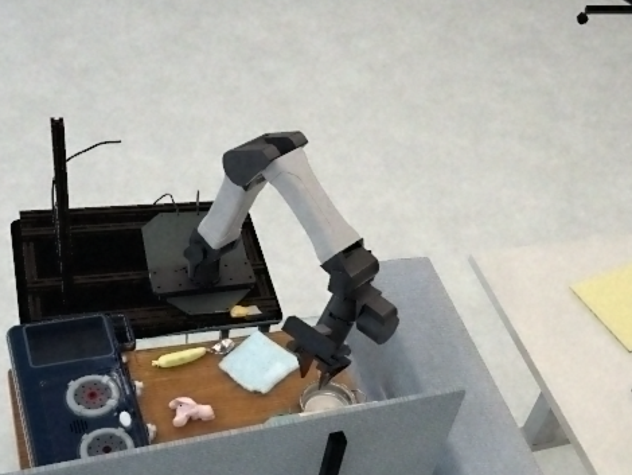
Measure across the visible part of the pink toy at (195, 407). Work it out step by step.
Real size ≈ 5.6 cm
Edge pixels: (176, 412), (209, 405)
Size in pixels = sqrt((209 - 176)^2 + (412 - 405)^2) = 34 px
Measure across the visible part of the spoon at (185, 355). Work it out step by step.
Real size ≈ 15.0 cm
Edge pixels: (153, 364), (233, 344)
Size in pixels = sqrt((233 - 153)^2 + (364 - 344)^2) = 82 px
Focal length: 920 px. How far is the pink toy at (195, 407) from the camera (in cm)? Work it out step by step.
Distance = focal length * real size / size in pixels = 920 * 5.6 / 34 = 151.5 cm
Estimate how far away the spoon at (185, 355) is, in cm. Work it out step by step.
Distance = focal length * real size / size in pixels = 920 * 15.0 / 82 = 168.3 cm
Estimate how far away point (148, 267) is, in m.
1.842
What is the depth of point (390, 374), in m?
1.805
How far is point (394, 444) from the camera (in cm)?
141.3
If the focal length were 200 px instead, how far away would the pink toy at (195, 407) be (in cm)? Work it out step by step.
Distance = focal length * real size / size in pixels = 200 * 5.6 / 34 = 32.9 cm
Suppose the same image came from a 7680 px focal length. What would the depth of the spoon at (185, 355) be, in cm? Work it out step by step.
Distance = focal length * real size / size in pixels = 7680 * 15.0 / 82 = 1404.9 cm
